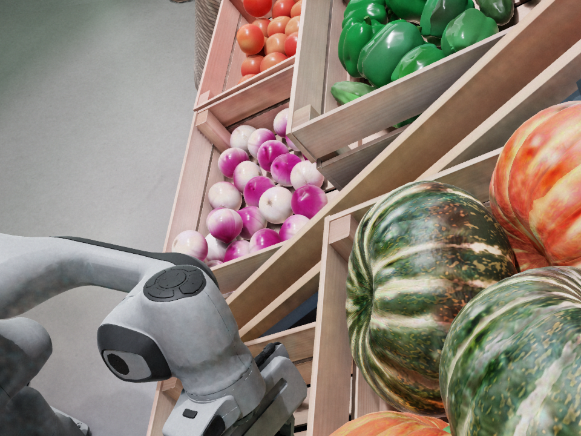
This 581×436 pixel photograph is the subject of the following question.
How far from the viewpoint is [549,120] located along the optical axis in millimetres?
646

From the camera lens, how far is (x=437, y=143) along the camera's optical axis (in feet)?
2.931

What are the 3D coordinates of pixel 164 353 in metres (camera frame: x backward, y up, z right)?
(-0.874, -0.152, -0.141)

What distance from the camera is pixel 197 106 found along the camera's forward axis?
61.23 inches

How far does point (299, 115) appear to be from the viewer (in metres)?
0.981

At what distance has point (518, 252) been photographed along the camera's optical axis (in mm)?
711

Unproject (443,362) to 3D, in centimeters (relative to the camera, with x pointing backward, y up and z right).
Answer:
(-51.1, -9.4, 9.9)

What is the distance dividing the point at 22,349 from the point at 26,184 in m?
0.984

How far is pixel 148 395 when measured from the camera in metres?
1.721

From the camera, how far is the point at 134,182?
7.164ft

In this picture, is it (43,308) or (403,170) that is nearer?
(403,170)

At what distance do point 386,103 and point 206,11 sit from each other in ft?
4.452

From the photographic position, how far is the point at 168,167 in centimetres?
220.6

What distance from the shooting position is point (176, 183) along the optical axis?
2159mm

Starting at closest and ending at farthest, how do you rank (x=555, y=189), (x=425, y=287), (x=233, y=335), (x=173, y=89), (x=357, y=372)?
(x=555, y=189), (x=425, y=287), (x=357, y=372), (x=233, y=335), (x=173, y=89)

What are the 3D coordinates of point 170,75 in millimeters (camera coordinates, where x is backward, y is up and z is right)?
(-2490, 453, -384)

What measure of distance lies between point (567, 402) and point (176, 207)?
1.031 metres

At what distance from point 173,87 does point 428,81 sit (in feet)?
5.459

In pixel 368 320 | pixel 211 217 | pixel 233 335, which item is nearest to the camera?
pixel 368 320

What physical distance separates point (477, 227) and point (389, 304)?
0.101 m

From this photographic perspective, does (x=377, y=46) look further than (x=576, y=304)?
Yes

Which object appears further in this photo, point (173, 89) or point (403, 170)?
point (173, 89)

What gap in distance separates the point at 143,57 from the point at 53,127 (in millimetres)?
394
